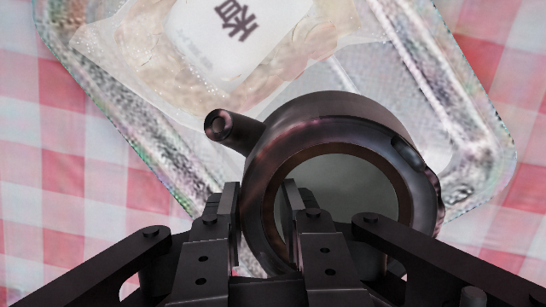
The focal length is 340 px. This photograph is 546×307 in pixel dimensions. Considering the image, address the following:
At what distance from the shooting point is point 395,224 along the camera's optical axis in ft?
0.350

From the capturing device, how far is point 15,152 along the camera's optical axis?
9.23 inches

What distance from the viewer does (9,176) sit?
240 mm

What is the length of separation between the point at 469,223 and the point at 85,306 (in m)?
0.225

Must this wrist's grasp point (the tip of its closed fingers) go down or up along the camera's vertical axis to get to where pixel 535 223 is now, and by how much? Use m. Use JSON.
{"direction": "down", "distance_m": 0.022}

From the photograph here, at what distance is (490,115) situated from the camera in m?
0.185

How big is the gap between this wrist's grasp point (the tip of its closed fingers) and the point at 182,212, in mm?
103

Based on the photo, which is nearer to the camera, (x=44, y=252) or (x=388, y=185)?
(x=388, y=185)

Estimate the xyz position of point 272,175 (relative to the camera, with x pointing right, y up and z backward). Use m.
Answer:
(0.000, -0.009, -0.139)

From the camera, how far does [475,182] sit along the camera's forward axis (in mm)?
201

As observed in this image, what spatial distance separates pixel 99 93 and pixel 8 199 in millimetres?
123

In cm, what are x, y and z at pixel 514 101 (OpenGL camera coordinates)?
(14.3, 3.1, -19.9)

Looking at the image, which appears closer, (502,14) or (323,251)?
(323,251)

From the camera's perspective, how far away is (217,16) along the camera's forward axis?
0.162 meters

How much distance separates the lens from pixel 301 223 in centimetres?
11.0

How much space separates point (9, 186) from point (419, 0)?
0.293m

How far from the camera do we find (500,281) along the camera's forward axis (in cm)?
7.8

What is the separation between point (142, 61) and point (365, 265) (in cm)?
14.8

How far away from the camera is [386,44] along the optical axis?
19.4 centimetres

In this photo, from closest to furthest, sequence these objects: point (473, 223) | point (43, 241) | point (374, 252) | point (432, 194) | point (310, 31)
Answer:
point (374, 252), point (432, 194), point (310, 31), point (473, 223), point (43, 241)

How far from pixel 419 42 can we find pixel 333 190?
0.095 metres

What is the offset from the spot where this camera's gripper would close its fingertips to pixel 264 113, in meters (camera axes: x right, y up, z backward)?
(0.000, 0.049, -0.058)

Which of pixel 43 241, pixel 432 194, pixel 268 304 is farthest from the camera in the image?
pixel 43 241

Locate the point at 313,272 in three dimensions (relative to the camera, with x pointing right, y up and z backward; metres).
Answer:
(0.009, -0.027, -0.076)

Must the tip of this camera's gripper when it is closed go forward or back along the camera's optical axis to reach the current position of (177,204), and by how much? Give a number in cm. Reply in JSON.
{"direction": "forward", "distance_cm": 8.2}

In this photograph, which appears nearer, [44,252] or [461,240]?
[461,240]

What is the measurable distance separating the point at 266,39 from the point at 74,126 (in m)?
0.149
